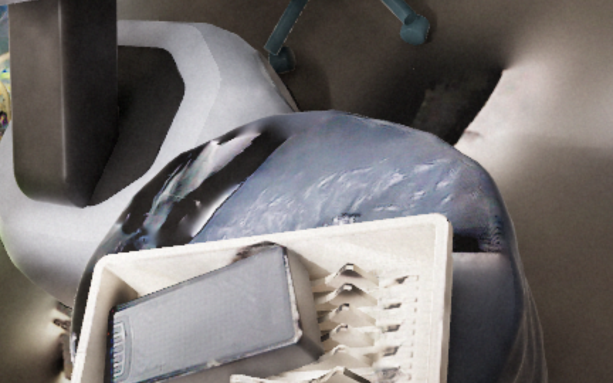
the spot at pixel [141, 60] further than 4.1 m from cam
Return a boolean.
False

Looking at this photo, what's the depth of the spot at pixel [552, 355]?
The depth of the spot at pixel [552, 355] is 1.60 m.

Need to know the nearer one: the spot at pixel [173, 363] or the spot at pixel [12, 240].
Checking the spot at pixel [173, 363] against the spot at pixel [12, 240], the one with less depth is the spot at pixel [173, 363].

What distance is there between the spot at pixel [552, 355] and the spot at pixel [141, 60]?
The actual distance between the spot at pixel [552, 355] and the spot at pixel [141, 60] is close to 0.86 m.

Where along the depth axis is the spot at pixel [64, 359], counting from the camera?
The distance from the camera to the spot at pixel [64, 359] is 2.01 m.

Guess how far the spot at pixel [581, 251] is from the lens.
The camera depth at the spot at pixel [581, 251] is 1.66 m.

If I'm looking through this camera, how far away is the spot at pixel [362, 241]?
The distance from the camera to the spot at pixel [362, 241] comes out to 1.21 m.

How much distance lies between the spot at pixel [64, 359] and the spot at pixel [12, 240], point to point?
The actual distance between the spot at pixel [64, 359] and the spot at pixel [12, 240] is close to 0.29 m.

